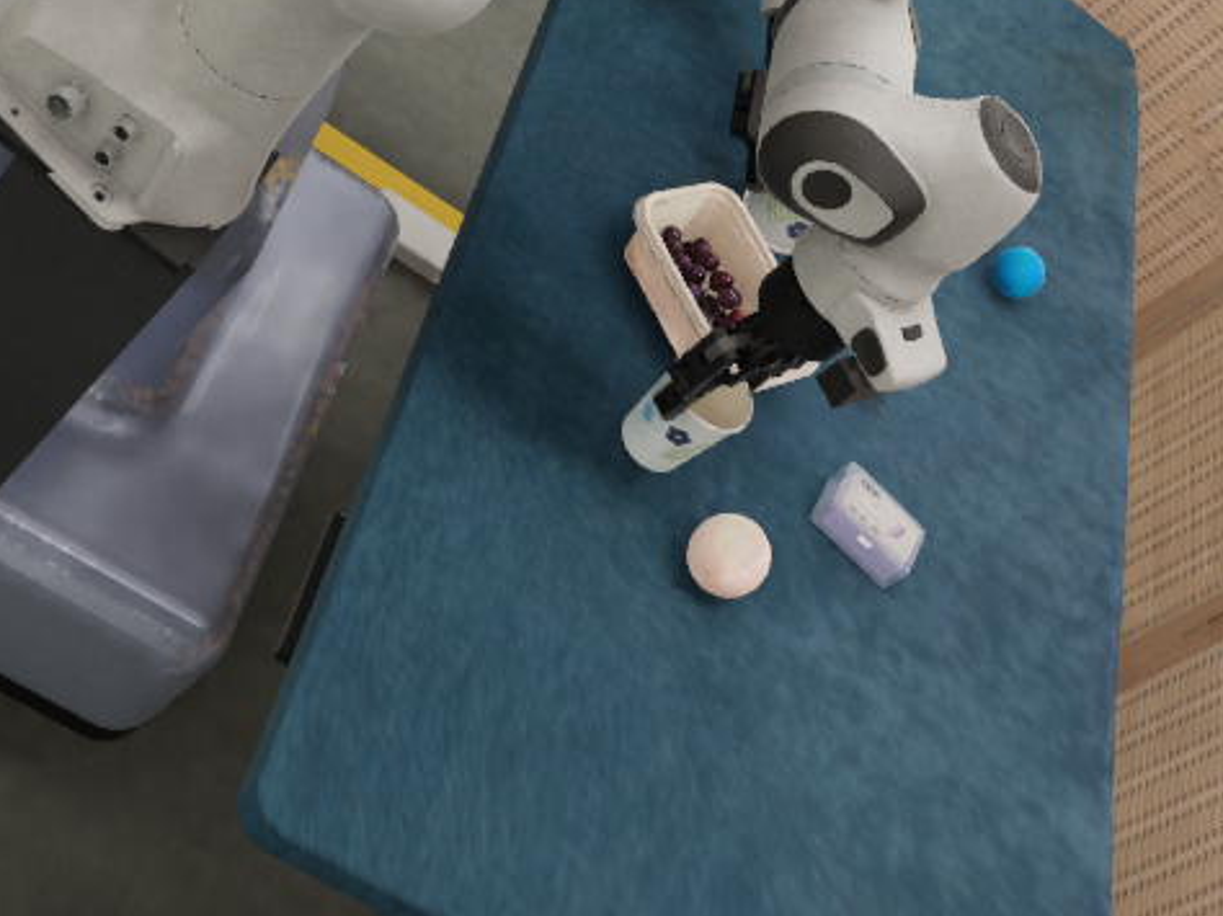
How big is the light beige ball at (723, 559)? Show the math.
Physical span ≈ 6.1 cm
Edges: (699, 584), (758, 525)
Span in the image = √((758 − 699)² + (584 − 525)²) = 83 px
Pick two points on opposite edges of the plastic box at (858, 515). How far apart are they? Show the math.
Physical span ≈ 9.4 cm
Edges: (825, 484), (910, 565)
Span in the image = √((910 − 825)² + (565 − 484)²) = 117 px
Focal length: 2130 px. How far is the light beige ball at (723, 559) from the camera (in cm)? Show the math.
Depth = focal length × physical span / span in the image = 2130 × 6.1 / 83 = 156.5 cm
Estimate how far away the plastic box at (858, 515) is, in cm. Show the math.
Depth = focal length × physical span / span in the image = 2130 × 9.4 / 117 = 171.1 cm
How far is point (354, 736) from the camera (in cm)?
134.0
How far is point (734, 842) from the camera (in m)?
1.489
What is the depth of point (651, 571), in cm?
157.5
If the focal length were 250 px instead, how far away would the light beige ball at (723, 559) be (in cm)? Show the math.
Depth = focal length × physical span / span in the image = 250 × 6.1 / 83 = 18.4 cm
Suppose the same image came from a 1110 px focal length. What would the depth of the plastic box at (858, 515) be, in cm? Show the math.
Depth = focal length × physical span / span in the image = 1110 × 9.4 / 117 = 89.2 cm
